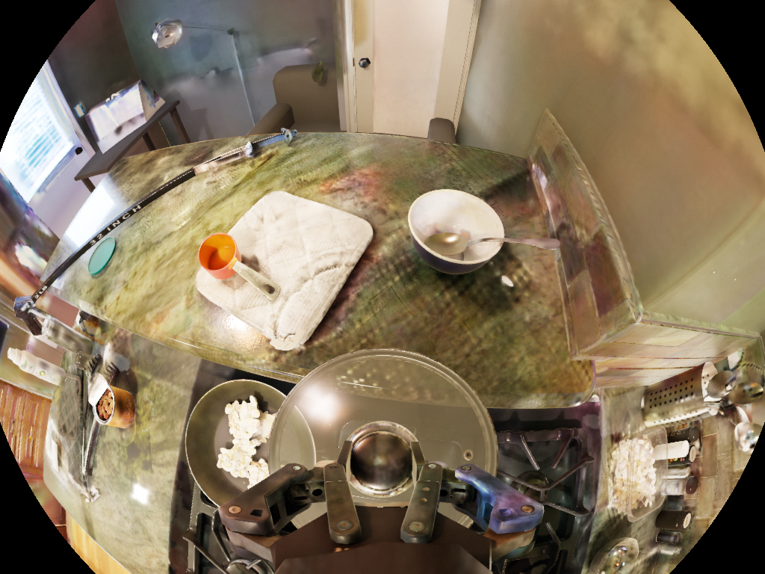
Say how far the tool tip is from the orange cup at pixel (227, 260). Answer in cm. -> approximately 30.3 centimetres
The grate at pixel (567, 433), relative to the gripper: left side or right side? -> right
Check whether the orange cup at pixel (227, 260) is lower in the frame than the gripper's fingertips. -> no
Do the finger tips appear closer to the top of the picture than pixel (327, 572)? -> yes
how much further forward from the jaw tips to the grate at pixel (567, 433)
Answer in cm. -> approximately 19.2 centimetres
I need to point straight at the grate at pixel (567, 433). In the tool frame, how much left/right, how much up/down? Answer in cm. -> right 31.0 centimetres; down 10.2 centimetres
